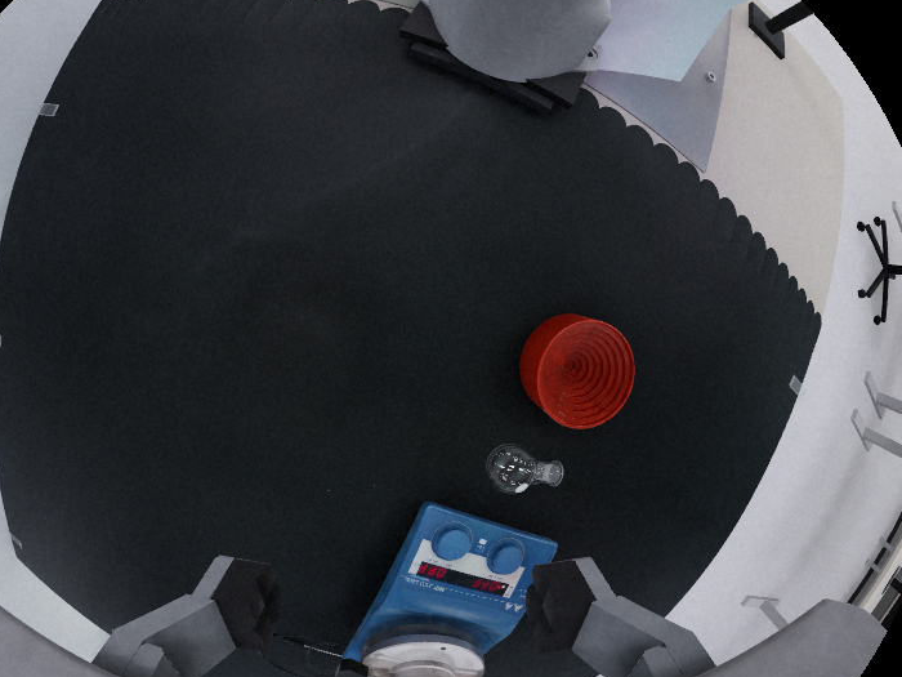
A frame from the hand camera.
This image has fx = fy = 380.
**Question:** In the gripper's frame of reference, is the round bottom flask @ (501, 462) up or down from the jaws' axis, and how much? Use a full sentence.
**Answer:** The TCP, moving up or down in gripper coordinates to center on the round bottom flask @ (501, 462), needs to go 7.8 cm down.

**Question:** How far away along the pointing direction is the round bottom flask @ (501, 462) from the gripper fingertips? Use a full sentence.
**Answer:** The along-axis distance from the fingertips to the round bottom flask @ (501, 462) works out to 22.3 cm.

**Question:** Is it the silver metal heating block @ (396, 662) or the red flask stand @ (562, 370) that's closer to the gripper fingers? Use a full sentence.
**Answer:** Of the silver metal heating block and the red flask stand @ (562, 370), the fingers are closer to the red flask stand.

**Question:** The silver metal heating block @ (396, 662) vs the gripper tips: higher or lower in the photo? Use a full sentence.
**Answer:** In the photo, the silver metal heating block @ (396, 662) appears lower than the gripper tips.

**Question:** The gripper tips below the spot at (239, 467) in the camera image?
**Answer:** Yes.

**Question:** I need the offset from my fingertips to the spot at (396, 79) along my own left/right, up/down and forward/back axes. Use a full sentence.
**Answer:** The fingertips will meet the spot at (396, 79) after a gripper-frame move of 0.9 cm left, 27.6 cm up and 26.3 cm forward.

